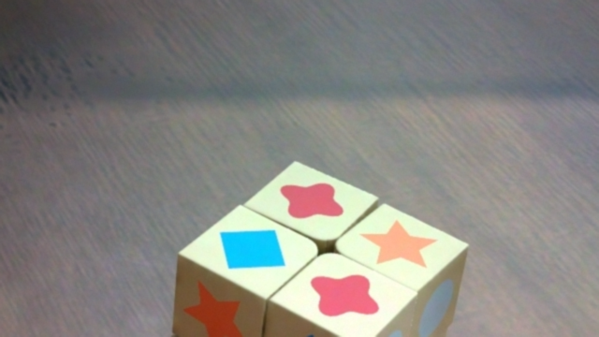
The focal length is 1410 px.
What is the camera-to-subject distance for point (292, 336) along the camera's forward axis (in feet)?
1.009

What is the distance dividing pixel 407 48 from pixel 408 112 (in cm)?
4.5

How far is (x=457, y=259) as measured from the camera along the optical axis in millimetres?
329

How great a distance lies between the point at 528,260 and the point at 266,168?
0.085 meters

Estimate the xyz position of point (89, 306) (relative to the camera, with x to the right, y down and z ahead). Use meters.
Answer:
(-0.056, 0.037, 0.374)

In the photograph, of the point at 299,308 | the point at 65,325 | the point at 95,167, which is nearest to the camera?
the point at 299,308

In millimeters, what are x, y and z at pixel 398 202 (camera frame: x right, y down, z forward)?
(30, 10, 431)

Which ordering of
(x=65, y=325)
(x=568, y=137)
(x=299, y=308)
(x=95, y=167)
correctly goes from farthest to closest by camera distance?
1. (x=568, y=137)
2. (x=95, y=167)
3. (x=65, y=325)
4. (x=299, y=308)

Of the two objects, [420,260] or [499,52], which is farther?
[499,52]

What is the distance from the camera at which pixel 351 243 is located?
0.327m

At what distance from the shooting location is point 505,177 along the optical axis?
449mm

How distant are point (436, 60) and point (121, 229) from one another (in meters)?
0.155

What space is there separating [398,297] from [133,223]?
118 millimetres

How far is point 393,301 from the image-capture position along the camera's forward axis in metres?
0.311

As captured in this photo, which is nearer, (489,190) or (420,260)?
(420,260)

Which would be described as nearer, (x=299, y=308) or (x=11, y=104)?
(x=299, y=308)

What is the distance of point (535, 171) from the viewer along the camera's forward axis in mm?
454

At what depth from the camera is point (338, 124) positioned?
46.3 cm

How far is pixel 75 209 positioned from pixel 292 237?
105 mm

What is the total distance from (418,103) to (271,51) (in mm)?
57

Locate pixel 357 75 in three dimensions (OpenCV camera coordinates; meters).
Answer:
(0.020, -0.032, 0.492)

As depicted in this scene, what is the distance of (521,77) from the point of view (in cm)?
50.5

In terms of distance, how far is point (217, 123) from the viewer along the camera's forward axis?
456 millimetres
